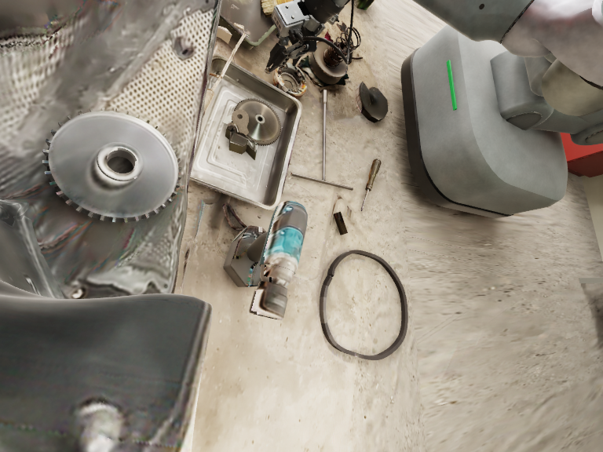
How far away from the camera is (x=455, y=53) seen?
768mm

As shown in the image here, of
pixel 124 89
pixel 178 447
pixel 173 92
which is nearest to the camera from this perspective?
pixel 178 447

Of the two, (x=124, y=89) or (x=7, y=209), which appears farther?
(x=124, y=89)

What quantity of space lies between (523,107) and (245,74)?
2.368ft

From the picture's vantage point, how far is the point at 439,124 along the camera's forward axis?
2.562ft

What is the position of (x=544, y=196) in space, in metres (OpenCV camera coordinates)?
(0.756, -0.092, 0.845)

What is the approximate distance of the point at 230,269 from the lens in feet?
1.760

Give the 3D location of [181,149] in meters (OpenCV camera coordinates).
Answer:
(-0.131, -0.084, 0.297)

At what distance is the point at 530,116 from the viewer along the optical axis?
0.738 m

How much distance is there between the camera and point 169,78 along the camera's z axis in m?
0.292

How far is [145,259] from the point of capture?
272mm

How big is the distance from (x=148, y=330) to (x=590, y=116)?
1.146m

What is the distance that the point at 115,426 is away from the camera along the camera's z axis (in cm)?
8.5

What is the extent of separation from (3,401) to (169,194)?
22.0 cm

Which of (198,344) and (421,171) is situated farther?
(421,171)

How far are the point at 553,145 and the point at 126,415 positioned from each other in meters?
1.246

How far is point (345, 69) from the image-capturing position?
83.1cm
